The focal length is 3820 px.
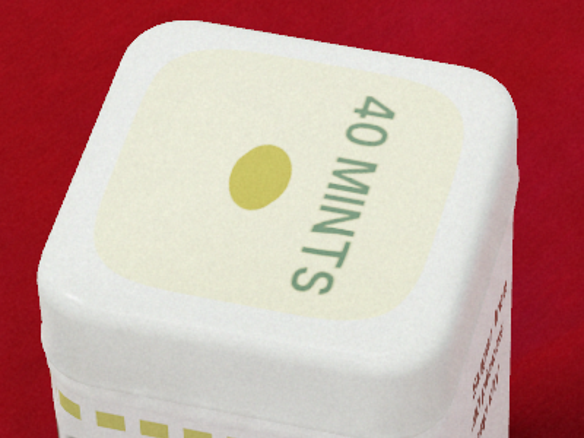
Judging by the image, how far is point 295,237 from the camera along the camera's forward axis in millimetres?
380

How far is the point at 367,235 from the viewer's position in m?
0.380

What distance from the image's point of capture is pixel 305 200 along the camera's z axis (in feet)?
1.256

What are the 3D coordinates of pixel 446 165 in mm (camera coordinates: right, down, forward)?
(16, -5, 386)

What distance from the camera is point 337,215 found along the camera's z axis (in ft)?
1.252

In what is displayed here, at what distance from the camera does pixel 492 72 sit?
504mm

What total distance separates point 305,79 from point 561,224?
9.9cm

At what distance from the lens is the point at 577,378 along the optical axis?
0.469 m

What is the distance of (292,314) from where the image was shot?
1.224 feet

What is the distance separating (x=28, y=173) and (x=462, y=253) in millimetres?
127

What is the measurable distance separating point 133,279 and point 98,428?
2.0 centimetres

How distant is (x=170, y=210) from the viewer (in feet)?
1.255

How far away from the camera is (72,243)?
1.247ft

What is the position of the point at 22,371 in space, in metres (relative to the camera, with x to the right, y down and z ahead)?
(-0.033, 0.019, 0.473)

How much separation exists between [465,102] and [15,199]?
11.4 cm

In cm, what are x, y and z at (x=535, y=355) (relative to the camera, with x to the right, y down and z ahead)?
(3.0, 1.7, 47.2)
